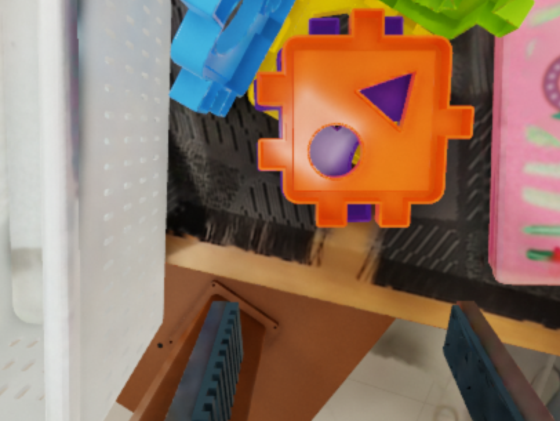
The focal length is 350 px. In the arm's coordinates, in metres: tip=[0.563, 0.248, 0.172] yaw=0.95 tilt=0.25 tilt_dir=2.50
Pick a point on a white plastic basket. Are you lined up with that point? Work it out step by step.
White plastic basket: pixel (48, 10)
Going straight down, the gripper lands at: (323, 230)
Error right in the image ≈ -0.095 m
Error up in the image ≈ 0.108 m
Image right, in the arm's axes = (cos(yaw), sin(yaw)) = (cos(0.95), sin(0.95)) = (0.582, 0.813)
Image up, in the arm's axes = (-sin(yaw), cos(yaw)) = (-0.813, 0.582)
Move = error right * image right + error up * image up = -0.095 * (0.582, 0.813) + 0.108 * (-0.813, 0.582) = (-0.143, -0.014) m
New position = tip + move = (0.563, 0.248) + (-0.143, -0.014) = (0.420, 0.234) m
Length of the move = sqrt((-0.143)^2 + (-0.014)^2) = 0.144 m
Lined up (within 0.02 m)? 0.144 >= 0.02, so no
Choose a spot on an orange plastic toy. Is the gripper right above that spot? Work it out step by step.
Orange plastic toy: pixel (328, 75)
Going straight down, the gripper lands at: (323, 230)
Error right in the image ≈ 0.000 m
Error up in the image ≈ 0.101 m
Image right, in the arm's axes = (cos(yaw), sin(yaw)) = (cos(0.95), sin(0.95)) = (0.582, 0.813)
Image up, in the arm's axes = (-sin(yaw), cos(yaw)) = (-0.813, 0.582)
Move = error right * image right + error up * image up = 0.000 * (0.582, 0.813) + 0.101 * (-0.813, 0.582) = (-0.082, 0.059) m
New position = tip + move = (0.563, 0.248) + (-0.082, 0.059) = (0.481, 0.307) m
Length of the move = sqrt((-0.082)^2 + 0.059^2) = 0.101 m
Lined up (within 0.02 m)? 0.101 >= 0.02, so no
